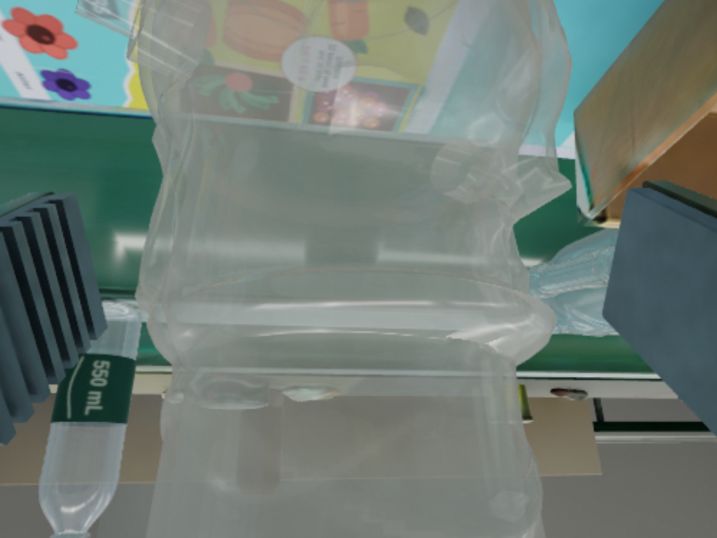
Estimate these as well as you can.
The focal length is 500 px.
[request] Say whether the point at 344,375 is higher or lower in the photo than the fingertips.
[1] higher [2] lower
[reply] [2]
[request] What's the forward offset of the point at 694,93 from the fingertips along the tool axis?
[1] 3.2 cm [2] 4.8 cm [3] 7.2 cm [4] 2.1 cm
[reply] [3]
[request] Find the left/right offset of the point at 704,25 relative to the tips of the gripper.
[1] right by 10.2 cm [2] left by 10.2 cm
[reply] [1]
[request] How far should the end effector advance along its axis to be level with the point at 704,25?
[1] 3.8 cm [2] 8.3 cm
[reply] [2]
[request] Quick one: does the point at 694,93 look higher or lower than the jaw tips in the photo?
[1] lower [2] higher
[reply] [2]
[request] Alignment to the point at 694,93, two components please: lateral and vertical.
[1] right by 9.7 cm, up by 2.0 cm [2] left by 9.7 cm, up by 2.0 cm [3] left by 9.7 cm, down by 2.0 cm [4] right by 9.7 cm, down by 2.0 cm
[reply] [1]
